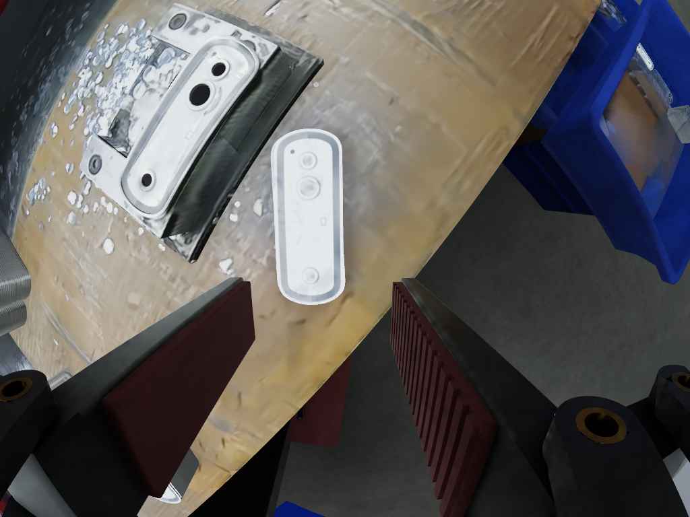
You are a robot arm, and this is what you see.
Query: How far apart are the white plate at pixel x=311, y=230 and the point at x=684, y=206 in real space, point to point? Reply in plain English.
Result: The distance of the white plate at pixel x=311, y=230 from the point at x=684, y=206 is about 76.6cm.
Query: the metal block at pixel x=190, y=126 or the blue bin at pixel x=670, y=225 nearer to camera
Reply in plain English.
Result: Weighing the metal block at pixel x=190, y=126 against the blue bin at pixel x=670, y=225 for camera distance, the nearer is the metal block.
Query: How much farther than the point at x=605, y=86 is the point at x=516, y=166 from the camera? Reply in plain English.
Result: From the camera, the point at x=516, y=166 is more distant than the point at x=605, y=86 by 51.9cm.
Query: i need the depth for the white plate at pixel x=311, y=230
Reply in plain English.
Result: In camera coordinates, the white plate at pixel x=311, y=230 has a depth of 17.0cm.
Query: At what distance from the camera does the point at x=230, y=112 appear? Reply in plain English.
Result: The range from the camera to the point at x=230, y=112 is 12.6cm.
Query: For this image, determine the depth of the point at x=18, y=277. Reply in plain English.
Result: The camera is separated from the point at x=18, y=277 by 17.2cm.
